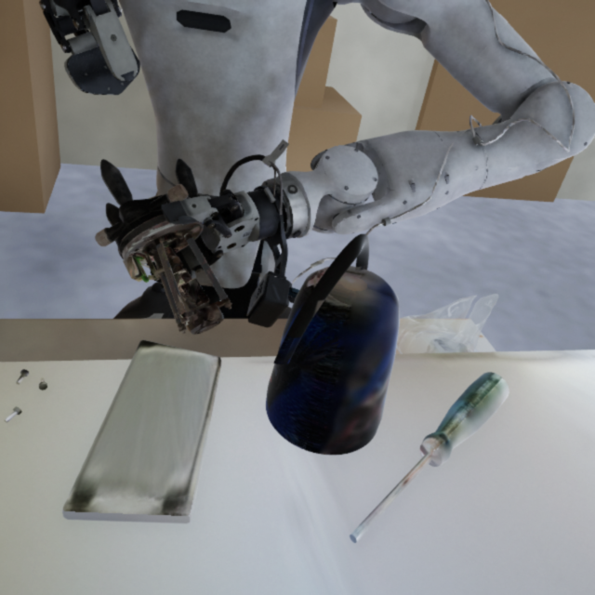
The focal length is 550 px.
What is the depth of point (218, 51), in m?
0.719
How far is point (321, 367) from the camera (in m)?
0.382
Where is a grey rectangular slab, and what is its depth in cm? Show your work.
Location: (135, 472)
Endpoints: (100, 428), (205, 448)
Size in the image = sqrt((205 - 100)^2 + (448 - 428)^2) = 107 px
True size ≈ 7.7 cm
Distance = focal length * true size / size in the image = 550 * 7.7 / 107 = 39.6 cm
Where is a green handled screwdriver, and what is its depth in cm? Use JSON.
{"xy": [463, 424], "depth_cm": 43.8}
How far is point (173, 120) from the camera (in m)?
0.821
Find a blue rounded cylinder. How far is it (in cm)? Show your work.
Location: (304, 406)
Endpoints: (283, 331), (395, 354)
Size in the image = sqrt((395 - 283)^2 + (354 - 331)^2) = 114 px
True size ≈ 8.3 cm
Distance = focal length * true size / size in the image = 550 * 8.3 / 114 = 40.0 cm
